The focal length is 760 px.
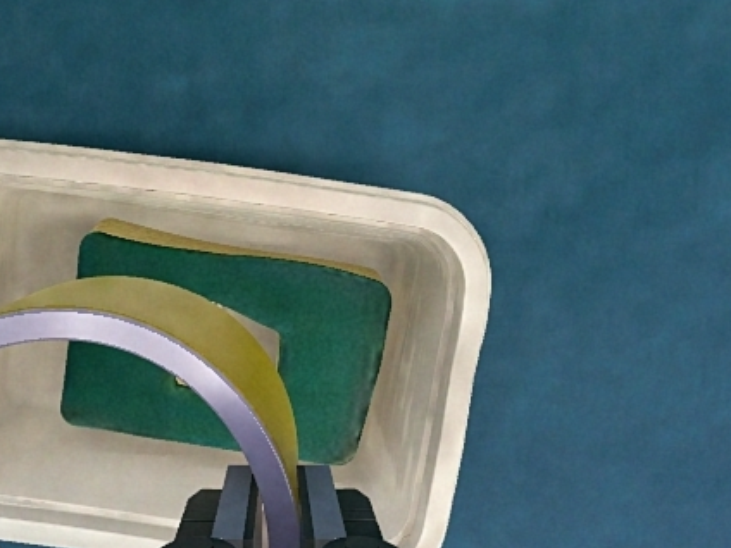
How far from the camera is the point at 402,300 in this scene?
10.81 inches

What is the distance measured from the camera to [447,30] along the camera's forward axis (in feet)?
0.907

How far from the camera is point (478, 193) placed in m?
0.289

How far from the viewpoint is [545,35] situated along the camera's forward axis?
28.0cm

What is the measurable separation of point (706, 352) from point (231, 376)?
23.2cm

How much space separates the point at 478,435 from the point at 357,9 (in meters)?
0.168

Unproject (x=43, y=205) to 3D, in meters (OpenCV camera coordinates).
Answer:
(-0.120, -0.025, 0.272)

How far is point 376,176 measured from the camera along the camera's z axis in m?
0.284

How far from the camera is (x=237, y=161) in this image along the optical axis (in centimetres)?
27.8

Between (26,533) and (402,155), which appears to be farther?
(402,155)

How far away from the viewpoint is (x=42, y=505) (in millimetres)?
242

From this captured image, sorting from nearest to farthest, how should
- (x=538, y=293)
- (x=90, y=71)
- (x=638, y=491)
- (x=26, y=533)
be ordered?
(x=26, y=533), (x=90, y=71), (x=538, y=293), (x=638, y=491)

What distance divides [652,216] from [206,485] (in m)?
0.190

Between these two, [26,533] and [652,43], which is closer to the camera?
[26,533]

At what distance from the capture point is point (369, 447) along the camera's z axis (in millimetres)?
290

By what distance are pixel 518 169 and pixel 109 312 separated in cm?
19.4

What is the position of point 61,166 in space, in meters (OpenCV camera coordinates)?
(-0.088, -0.031, 0.213)

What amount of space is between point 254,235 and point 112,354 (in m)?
0.067

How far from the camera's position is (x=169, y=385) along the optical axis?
0.853 feet

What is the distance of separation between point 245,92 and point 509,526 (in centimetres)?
20.0

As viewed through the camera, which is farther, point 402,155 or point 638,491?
point 638,491

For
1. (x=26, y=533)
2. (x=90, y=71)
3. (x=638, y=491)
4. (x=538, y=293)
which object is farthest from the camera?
(x=638, y=491)

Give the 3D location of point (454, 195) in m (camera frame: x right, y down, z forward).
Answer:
(0.032, -0.029, 0.289)
